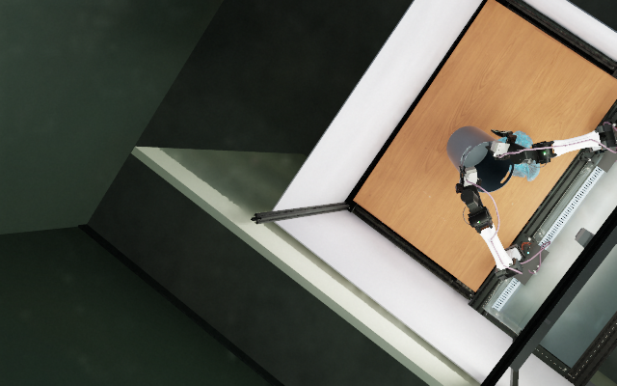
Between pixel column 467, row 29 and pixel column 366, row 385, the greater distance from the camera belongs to pixel column 366, row 385.
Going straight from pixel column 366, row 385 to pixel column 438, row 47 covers 2.04 metres.
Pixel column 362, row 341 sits 5.34 metres from the camera.
